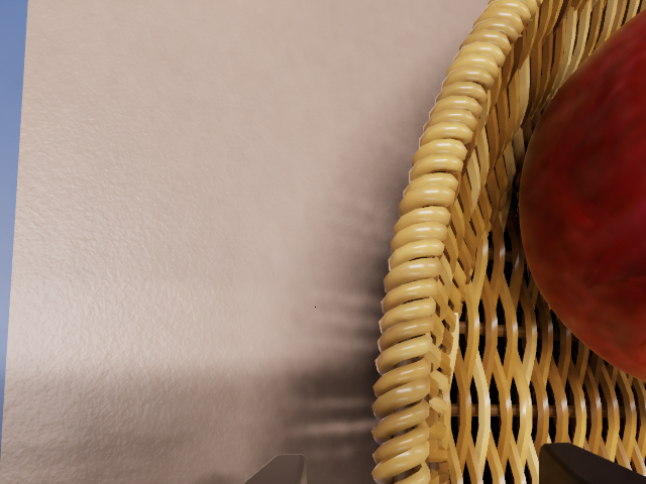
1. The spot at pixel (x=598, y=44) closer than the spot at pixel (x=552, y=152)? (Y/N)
N
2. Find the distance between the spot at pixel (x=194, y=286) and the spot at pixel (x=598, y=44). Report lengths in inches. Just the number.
4.1
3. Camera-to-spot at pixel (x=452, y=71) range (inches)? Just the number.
4.5
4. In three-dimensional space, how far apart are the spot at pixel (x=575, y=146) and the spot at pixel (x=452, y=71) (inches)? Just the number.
1.2
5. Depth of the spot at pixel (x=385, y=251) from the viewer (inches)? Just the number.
6.2
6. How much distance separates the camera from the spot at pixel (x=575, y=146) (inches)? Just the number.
5.0
